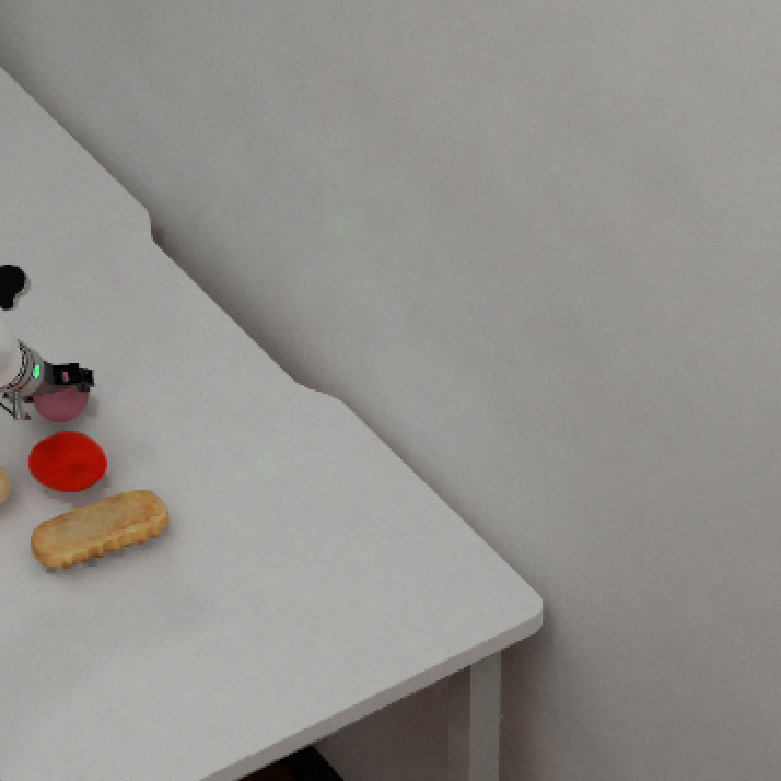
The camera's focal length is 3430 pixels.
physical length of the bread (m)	0.15
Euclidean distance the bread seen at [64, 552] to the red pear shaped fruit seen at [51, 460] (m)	0.12
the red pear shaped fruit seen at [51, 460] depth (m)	3.70
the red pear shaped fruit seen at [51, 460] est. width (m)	0.09
